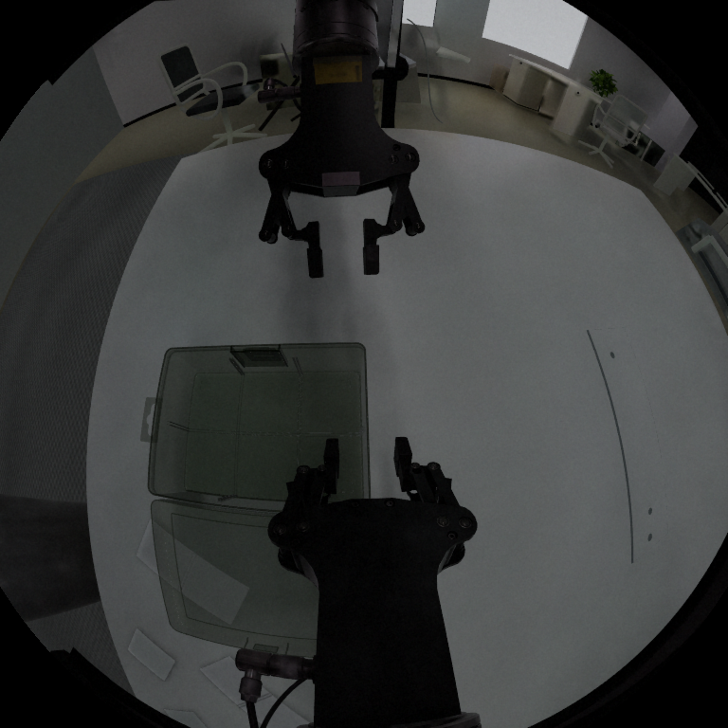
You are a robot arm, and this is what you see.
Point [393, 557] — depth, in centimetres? 9.6 cm.
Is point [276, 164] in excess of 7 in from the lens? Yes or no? No.
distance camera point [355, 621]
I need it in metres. 0.071 m.
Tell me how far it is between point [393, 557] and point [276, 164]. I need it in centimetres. 19.7 cm.
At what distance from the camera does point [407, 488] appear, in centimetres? 15.0 cm.
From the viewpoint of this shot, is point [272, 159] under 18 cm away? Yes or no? Yes.
